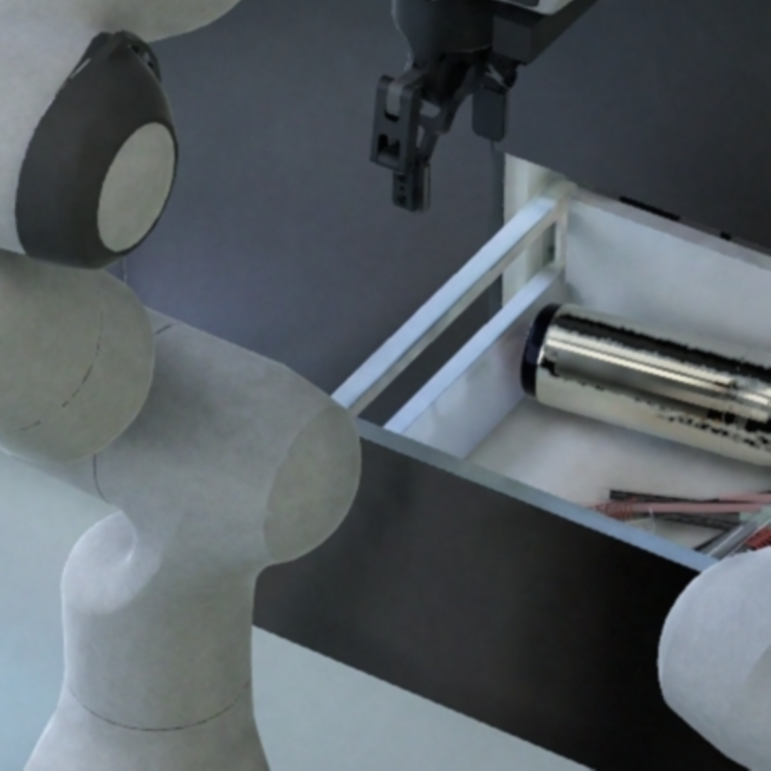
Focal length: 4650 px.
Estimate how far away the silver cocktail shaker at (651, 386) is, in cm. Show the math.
Real size ≈ 7.1 cm
Edges: (640, 431), (666, 327)
Size in pixels = √((666 - 640)² + (431 - 327)²) = 107 px
Depth = focal length · real size / size in pixels = 4650 · 7.1 / 107 = 308.6 cm
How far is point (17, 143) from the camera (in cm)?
227.1
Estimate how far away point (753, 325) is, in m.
3.110
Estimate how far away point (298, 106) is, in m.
3.219
